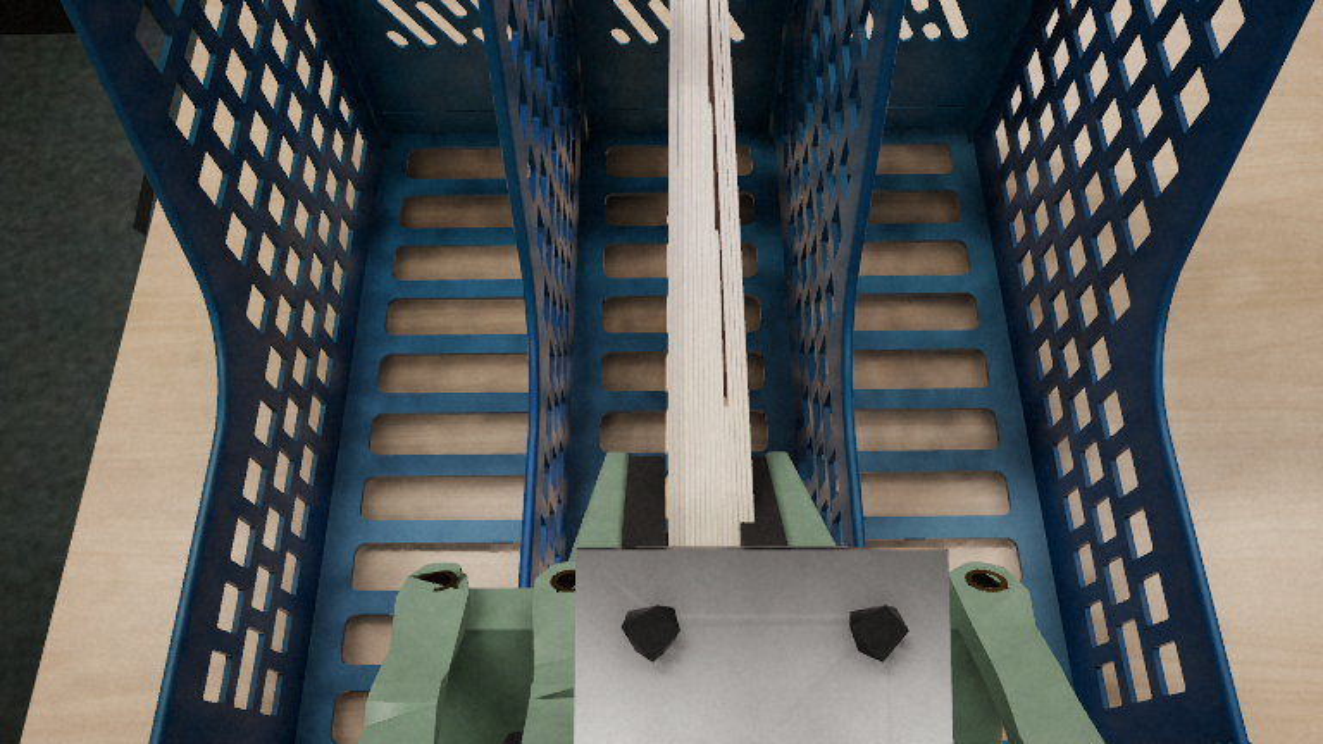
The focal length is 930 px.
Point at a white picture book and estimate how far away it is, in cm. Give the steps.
Pixel: (712, 479)
Endpoints: (666, 274), (742, 271)
Apparent span = √((742 − 666)² + (274 − 271)²) = 76 px
Actual span ≈ 1.5 cm
Distance = focal length × actual span / apparent span = 930 × 1.5 / 76 = 18.4 cm
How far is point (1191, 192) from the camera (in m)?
0.227
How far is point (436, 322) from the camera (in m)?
0.360
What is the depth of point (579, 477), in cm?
32.6
